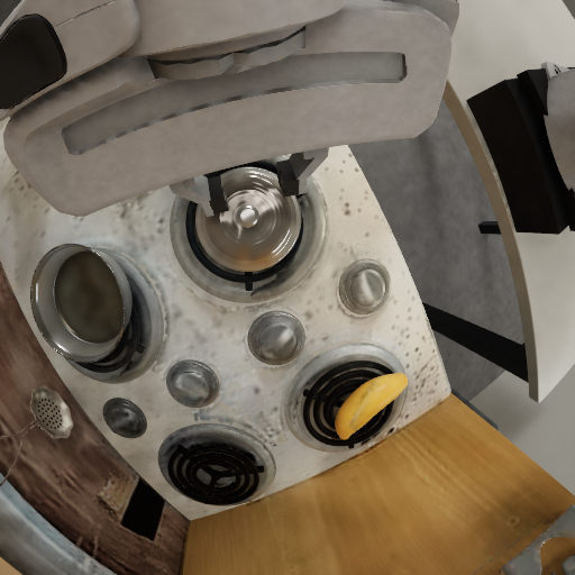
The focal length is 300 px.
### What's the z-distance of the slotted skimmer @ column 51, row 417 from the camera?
18.2cm.

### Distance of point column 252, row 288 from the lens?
23.6cm.

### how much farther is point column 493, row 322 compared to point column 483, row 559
101.8cm.

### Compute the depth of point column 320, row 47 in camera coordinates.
8.1cm.

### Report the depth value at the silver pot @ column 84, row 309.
21.3cm.

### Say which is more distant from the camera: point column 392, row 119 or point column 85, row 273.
Point column 85, row 273.

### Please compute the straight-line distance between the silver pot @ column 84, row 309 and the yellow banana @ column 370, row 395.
25.6cm.

